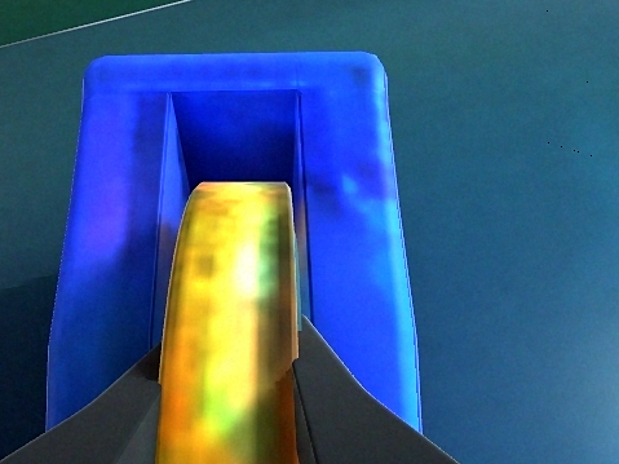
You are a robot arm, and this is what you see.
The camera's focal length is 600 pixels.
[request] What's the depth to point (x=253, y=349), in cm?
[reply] 7.6 cm from the camera.
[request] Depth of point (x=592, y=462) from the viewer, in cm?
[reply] That's 19.0 cm.
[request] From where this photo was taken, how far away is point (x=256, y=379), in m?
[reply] Roughly 0.074 m from the viewpoint.
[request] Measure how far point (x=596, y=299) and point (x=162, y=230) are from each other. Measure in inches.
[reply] About 6.6 in, straight-line.
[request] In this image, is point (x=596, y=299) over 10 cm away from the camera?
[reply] Yes
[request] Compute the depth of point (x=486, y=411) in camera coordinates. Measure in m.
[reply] Its depth is about 0.197 m.
